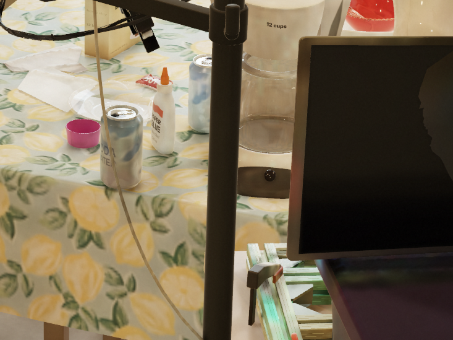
[request] Give me the longest visible dimension of the glue bottle located at column 160, row 109. (in feet) Reply in plain English.
[reply] Somewhere around 0.3 feet.
[request] How long would a straight line from the glue bottle located at column 160, row 109 to the white paper located at column 42, row 59 be (feet)? Reply in plain English.
[reply] Around 1.4 feet, point to point.
